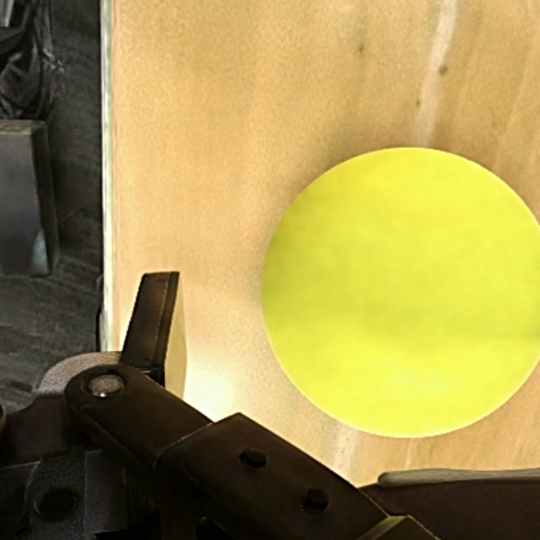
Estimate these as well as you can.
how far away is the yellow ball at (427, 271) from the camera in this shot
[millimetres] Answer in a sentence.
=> The estimated depth of the yellow ball at (427, 271) from the camera is 130 millimetres.
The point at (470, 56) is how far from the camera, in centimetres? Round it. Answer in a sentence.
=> The point at (470, 56) is at a depth of 17 centimetres.
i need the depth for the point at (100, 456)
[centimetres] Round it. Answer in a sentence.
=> The range from the camera to the point at (100, 456) is 10 centimetres.
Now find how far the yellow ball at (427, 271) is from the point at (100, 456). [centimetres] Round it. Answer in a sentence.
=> The direct distance between the point at (100, 456) and the yellow ball at (427, 271) works out to 6 centimetres.
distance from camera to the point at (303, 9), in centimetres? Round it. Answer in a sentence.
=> The distance from the camera to the point at (303, 9) is 16 centimetres.
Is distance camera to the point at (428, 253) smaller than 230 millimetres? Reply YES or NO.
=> YES.
